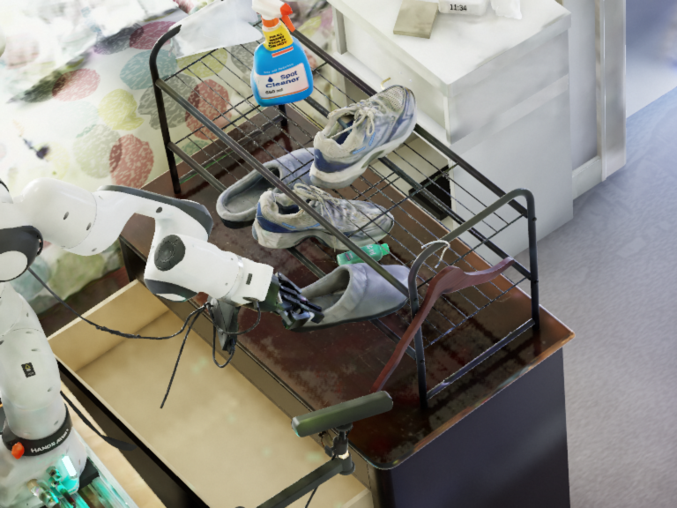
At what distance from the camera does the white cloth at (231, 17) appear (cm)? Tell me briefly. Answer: It's roughly 481 centimeters from the lens.
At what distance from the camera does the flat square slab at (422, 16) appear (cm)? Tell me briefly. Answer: It's roughly 545 centimeters from the lens.
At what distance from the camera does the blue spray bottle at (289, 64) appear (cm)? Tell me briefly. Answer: It's roughly 464 centimeters from the lens.
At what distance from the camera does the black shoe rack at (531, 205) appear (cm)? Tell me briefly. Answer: It's roughly 441 centimeters from the lens.
